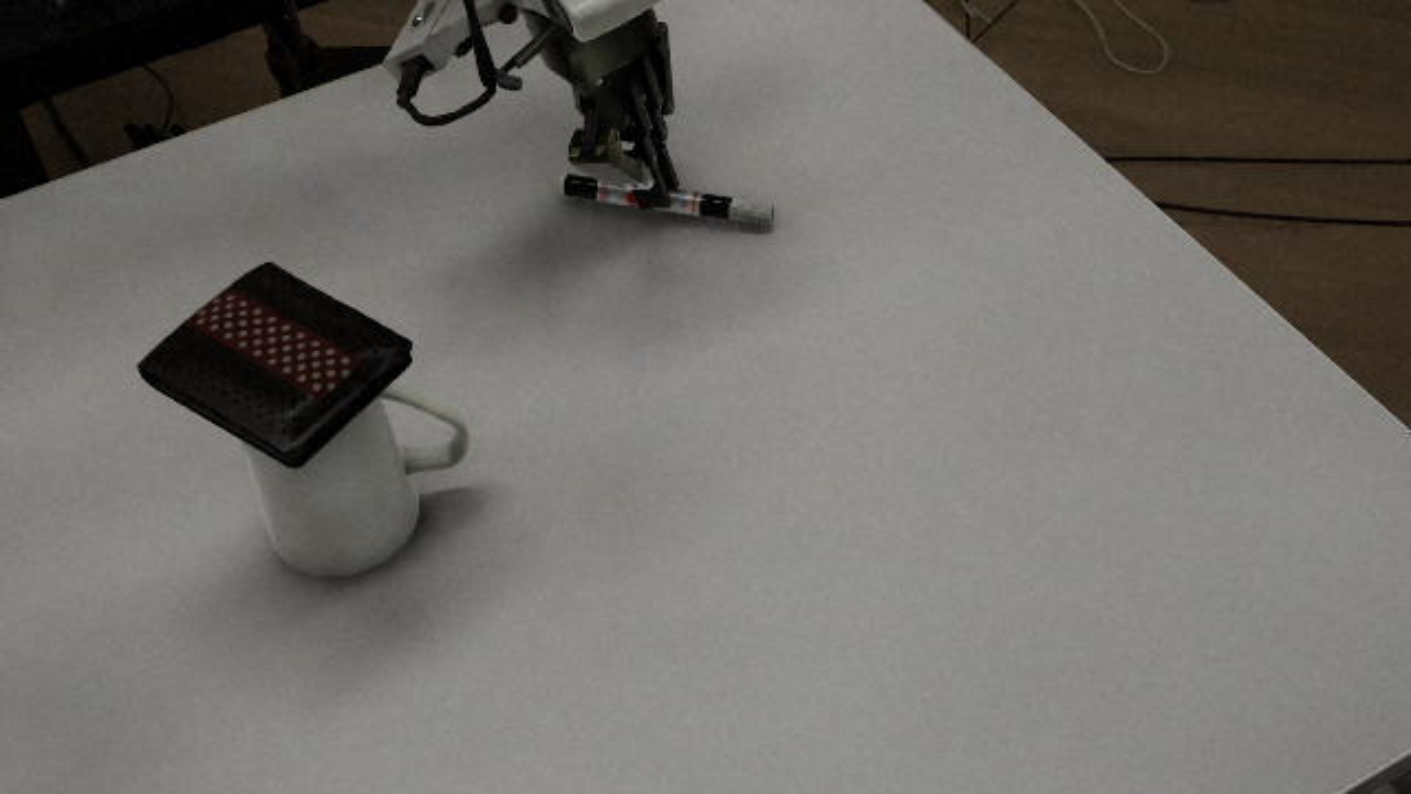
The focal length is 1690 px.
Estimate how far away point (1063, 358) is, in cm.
101.4
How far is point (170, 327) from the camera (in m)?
1.07
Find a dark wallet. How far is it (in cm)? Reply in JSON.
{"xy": [305, 380], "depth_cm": 82.3}
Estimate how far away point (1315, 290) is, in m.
2.05
